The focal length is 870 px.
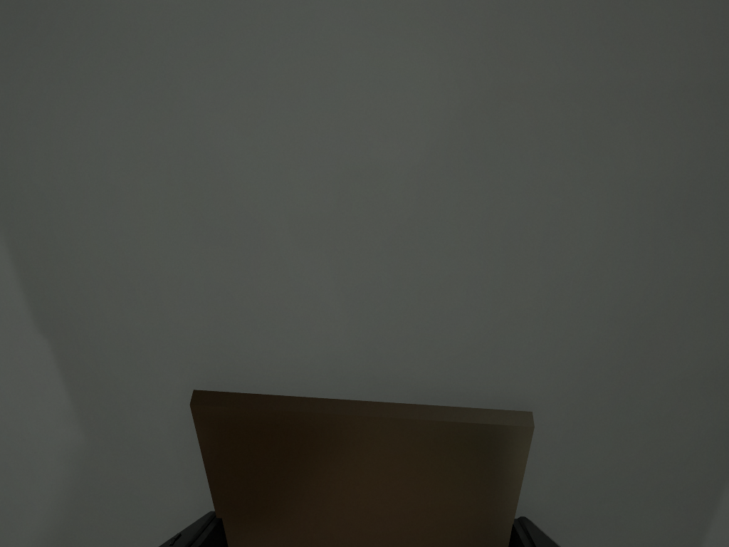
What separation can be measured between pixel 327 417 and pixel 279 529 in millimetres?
29

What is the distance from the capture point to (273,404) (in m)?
0.122

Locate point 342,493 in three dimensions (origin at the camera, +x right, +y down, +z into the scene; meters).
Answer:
(-0.003, 0.034, 0.132)

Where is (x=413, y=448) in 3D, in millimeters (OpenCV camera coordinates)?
(7, 25, 125)

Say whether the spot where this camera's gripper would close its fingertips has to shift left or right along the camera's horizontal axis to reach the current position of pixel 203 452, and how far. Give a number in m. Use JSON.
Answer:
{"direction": "left", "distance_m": 0.024}

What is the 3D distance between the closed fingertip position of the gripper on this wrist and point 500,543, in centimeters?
2.3

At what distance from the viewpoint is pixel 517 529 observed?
5.21 inches

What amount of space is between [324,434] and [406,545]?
30 millimetres

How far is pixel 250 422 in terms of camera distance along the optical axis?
0.402 ft

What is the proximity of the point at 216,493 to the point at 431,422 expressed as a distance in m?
0.037

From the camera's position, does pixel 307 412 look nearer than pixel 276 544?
Yes

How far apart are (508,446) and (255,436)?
36 mm

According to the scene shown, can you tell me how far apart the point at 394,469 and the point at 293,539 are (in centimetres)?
2.5

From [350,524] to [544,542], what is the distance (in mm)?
31

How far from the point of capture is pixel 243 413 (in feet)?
0.398

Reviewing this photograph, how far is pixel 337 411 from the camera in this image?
12.1cm

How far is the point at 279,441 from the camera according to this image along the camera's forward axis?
12.5 centimetres

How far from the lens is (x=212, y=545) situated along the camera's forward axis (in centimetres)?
13.0

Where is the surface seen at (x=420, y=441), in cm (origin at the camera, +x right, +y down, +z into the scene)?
(0.8, 2.4, 12.4)

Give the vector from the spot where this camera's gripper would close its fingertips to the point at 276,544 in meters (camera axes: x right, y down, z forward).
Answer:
(-0.014, 0.007, 0.003)

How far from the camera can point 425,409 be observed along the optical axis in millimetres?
122

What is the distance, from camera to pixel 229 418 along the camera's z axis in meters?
0.122
